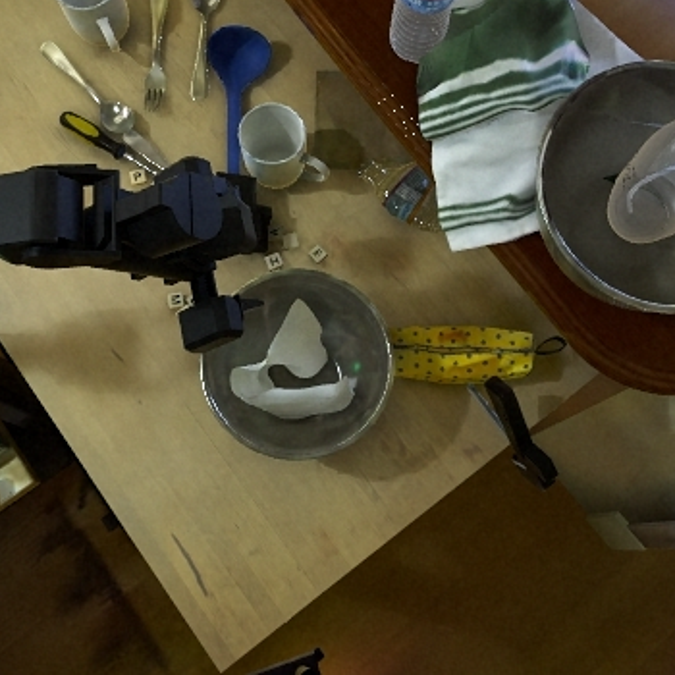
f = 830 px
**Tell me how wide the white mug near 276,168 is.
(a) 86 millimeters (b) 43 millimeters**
a

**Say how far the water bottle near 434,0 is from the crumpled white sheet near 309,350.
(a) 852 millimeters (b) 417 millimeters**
b

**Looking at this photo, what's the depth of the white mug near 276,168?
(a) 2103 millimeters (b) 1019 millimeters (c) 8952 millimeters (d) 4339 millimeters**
b

